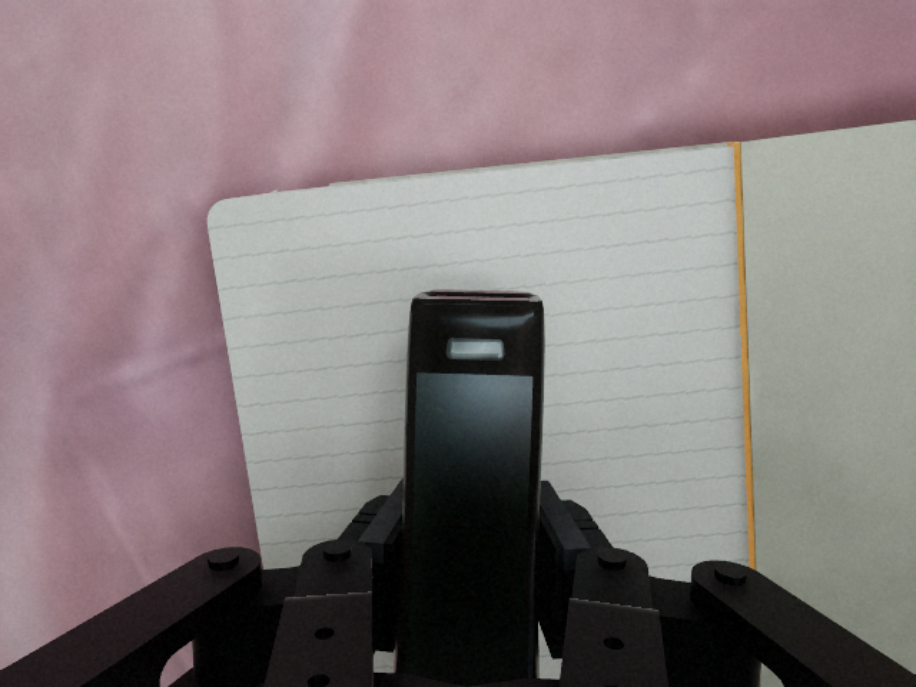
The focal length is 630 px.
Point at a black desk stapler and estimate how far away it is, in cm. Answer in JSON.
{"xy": [477, 367], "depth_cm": 11.7}
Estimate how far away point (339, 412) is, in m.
0.171
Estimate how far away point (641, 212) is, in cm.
16.0
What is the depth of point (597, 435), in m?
0.168
